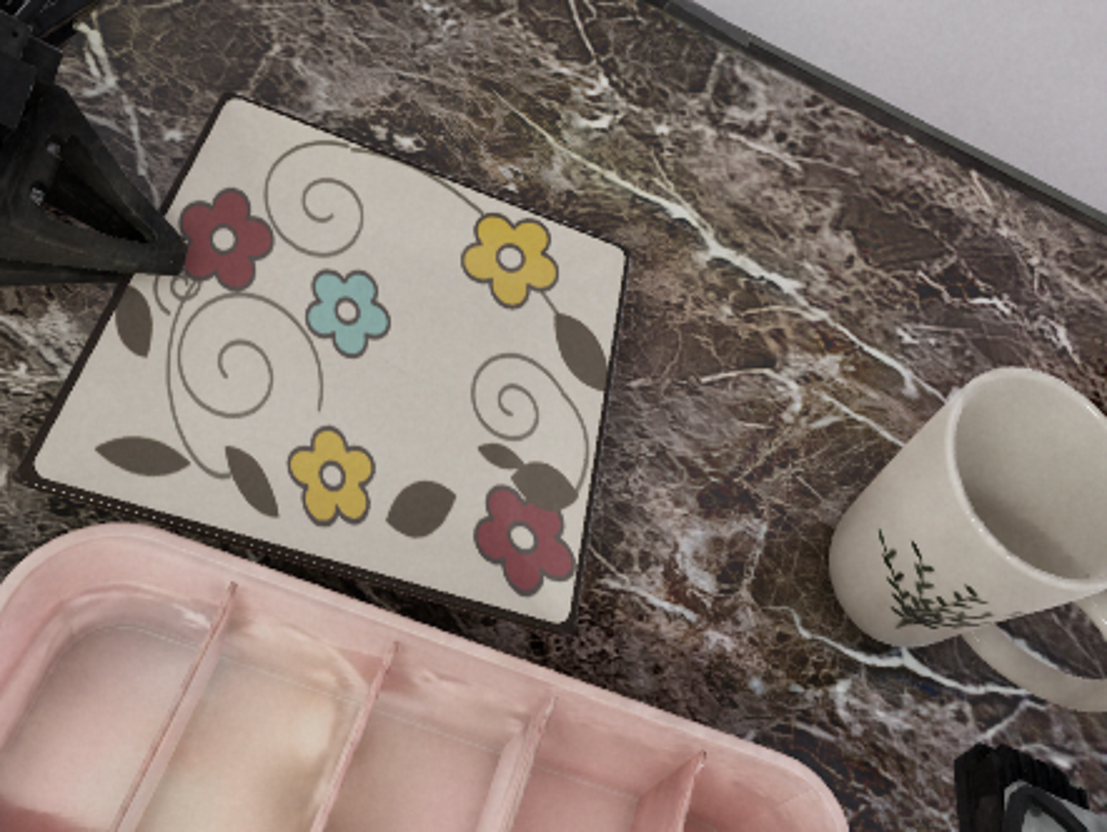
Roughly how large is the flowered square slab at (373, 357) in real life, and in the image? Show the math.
True size ≈ 20.4 cm
Edge pixels: (115, 285), (605, 423)
Size in the image = √((605 − 115)² + (423 − 285)²) = 509 px
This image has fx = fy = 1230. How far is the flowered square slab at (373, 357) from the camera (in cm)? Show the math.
Depth = focal length × true size ÷ size in the image = 1230 × 20.4 ÷ 509 = 49.3 cm
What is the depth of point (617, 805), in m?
0.505
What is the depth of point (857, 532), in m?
0.561
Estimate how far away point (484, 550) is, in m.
0.488
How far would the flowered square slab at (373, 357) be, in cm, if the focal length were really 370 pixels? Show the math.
Depth = focal length × true size ÷ size in the image = 370 × 20.4 ÷ 509 = 14.8 cm
